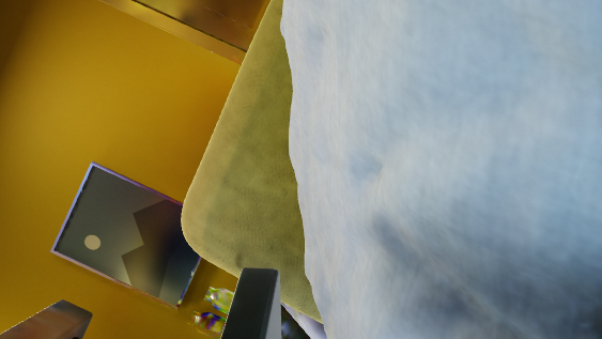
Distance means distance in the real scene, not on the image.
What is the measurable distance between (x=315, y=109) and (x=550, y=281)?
0.091 metres

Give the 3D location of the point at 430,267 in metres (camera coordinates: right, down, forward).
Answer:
(0.025, 0.019, 0.160)

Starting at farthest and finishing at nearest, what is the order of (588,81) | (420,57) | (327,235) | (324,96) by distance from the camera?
(327,235), (324,96), (420,57), (588,81)

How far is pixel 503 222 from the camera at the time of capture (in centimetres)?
12.9

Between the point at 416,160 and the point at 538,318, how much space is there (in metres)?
0.034

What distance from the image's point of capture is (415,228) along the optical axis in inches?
5.95

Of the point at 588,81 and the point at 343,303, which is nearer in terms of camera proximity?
the point at 588,81

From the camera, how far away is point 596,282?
121mm

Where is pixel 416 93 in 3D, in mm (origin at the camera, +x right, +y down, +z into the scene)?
(19, -13, 138)

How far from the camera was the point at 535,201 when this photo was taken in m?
0.122

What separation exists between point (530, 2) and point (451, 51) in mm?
19

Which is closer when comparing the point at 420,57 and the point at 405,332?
the point at 420,57

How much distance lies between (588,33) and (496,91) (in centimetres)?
2.1

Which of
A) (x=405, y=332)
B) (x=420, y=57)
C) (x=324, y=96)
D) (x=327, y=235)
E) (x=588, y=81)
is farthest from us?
(x=327, y=235)

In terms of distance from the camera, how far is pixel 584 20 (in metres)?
0.105

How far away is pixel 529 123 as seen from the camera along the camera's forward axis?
0.394 ft

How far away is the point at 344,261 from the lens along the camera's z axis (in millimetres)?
202

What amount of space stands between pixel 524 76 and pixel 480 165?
1.6cm

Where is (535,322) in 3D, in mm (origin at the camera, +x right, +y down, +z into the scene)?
(39, 25, 134)

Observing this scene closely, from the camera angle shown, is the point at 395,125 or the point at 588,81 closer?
the point at 588,81

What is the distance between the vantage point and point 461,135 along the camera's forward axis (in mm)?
132

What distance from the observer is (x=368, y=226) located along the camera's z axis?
176mm

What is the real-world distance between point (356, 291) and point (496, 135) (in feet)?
0.249
